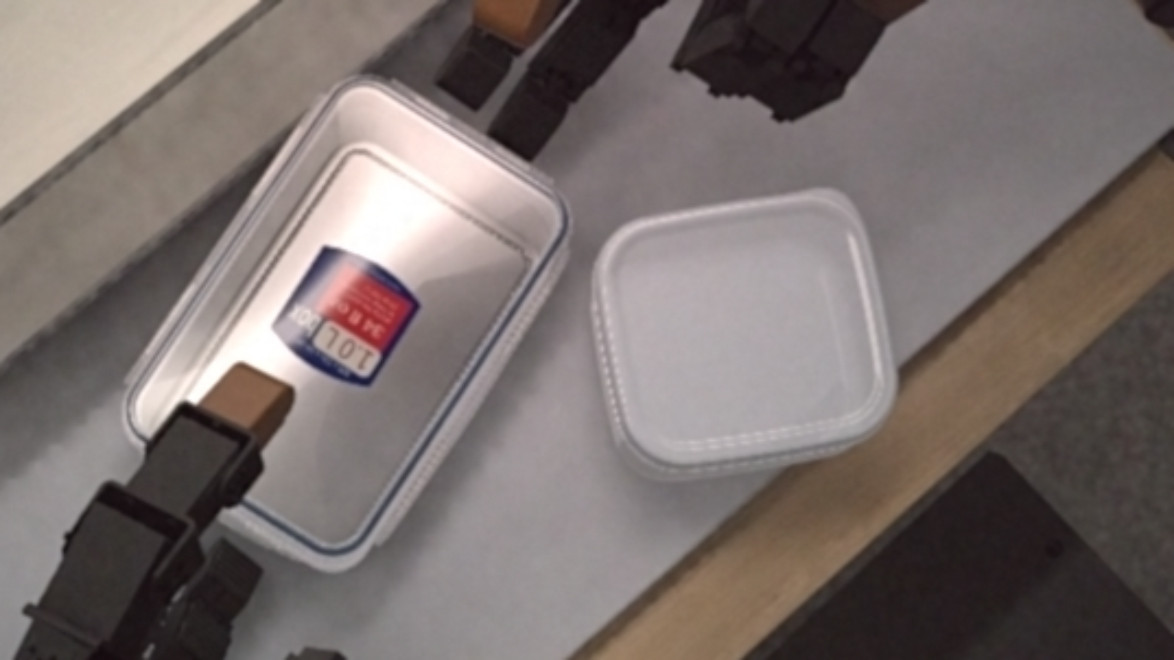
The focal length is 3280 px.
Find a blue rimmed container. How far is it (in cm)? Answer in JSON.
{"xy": [418, 215], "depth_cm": 140.1}
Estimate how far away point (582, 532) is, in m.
1.452
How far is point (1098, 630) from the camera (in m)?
1.694
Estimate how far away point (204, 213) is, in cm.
146.8
